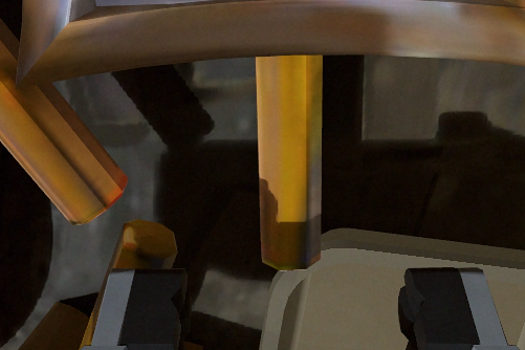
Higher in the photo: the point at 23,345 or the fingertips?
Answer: In the photo, the fingertips appear higher than the point at 23,345.
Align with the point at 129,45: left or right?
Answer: Hmm, left.
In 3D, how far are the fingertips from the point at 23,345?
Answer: The gap is 14.6cm.
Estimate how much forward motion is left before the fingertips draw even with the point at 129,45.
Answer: 1.3cm along the approach axis.
